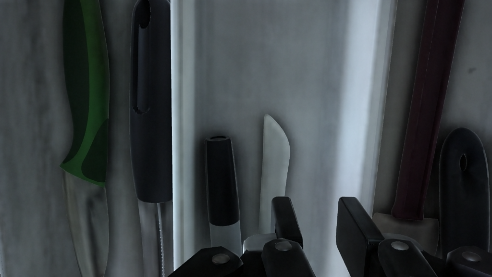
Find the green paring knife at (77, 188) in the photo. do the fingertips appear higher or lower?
Lower.

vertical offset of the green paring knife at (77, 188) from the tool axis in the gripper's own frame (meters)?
0.016 metres down.

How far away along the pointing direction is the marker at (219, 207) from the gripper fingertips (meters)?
About 0.068 metres.

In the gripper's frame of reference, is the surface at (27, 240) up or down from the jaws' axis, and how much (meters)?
0.040 metres down.

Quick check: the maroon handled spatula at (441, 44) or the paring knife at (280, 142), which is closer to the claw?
The paring knife.

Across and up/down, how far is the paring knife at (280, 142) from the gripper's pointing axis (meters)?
0.005 metres left, 0.011 metres up.

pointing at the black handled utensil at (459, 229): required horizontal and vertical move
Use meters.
0.098 metres right, 0.037 metres down.

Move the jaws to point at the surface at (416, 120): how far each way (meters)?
0.073 metres right, 0.024 metres up.

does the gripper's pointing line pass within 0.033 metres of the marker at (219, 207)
No.

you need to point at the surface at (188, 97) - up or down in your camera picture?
Up.

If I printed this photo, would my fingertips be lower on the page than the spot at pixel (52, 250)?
No.

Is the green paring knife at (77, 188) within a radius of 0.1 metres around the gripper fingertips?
No.

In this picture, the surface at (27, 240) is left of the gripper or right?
Left.

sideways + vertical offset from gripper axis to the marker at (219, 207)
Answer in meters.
0.040 metres left, 0.024 metres down.

